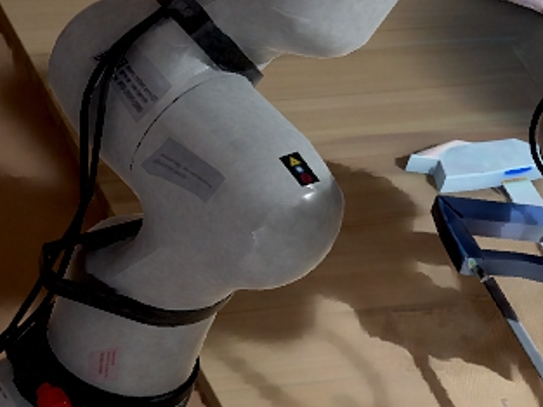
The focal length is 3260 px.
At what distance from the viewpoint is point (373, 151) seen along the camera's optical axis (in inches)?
113.67

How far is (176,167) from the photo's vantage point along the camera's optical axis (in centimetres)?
219.0

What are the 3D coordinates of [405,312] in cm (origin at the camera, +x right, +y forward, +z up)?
(11.1, 272.1, -9.1)

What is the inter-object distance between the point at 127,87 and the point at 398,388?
0.520 meters

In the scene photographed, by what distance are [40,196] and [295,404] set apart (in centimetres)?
29.8

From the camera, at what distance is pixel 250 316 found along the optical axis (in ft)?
8.724

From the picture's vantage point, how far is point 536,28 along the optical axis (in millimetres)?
3122

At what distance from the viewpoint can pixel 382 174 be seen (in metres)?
2.865

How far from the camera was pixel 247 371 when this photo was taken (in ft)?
8.542

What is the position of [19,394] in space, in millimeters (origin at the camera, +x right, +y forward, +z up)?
(-180, 2350, -137)

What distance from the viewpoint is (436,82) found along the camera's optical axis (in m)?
3.001

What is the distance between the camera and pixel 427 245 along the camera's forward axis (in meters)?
2.803
